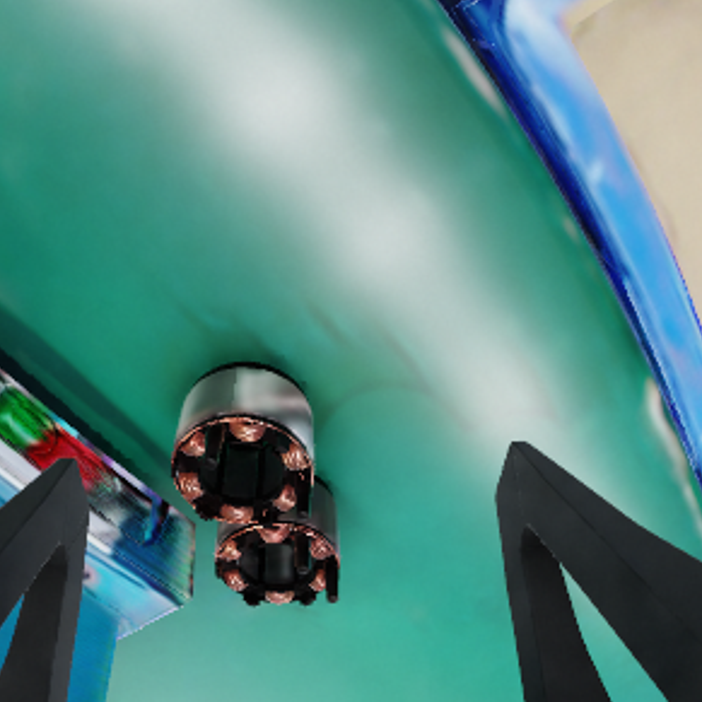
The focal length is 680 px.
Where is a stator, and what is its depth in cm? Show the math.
Location: (268, 570)
Edge pixels: (214, 541), (339, 541)
Span in pixels = 339 - 214 = 125 px
True span ≈ 4.7 cm
Depth = focal length × true span / span in pixels = 680 × 4.7 / 125 = 25.6 cm
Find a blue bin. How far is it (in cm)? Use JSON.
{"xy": [659, 314], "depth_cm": 22.1}
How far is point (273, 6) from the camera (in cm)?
17.5
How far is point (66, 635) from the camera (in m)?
0.102
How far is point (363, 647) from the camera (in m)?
0.342
